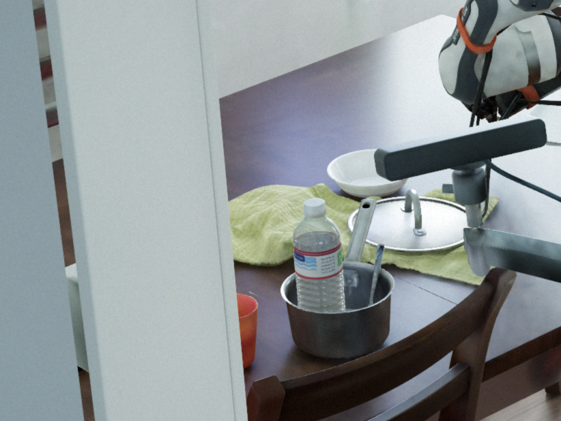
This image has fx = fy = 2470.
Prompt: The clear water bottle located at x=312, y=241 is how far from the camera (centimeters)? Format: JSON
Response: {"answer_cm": 328}

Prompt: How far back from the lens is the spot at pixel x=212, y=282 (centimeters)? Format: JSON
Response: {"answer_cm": 239}

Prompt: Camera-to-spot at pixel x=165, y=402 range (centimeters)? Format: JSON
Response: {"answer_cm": 240}

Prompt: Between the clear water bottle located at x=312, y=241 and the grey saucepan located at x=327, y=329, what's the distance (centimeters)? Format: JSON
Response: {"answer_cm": 12}

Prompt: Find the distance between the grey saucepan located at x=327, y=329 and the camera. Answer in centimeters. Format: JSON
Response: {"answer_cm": 328}

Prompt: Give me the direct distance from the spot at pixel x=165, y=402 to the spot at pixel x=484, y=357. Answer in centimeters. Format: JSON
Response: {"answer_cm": 87}

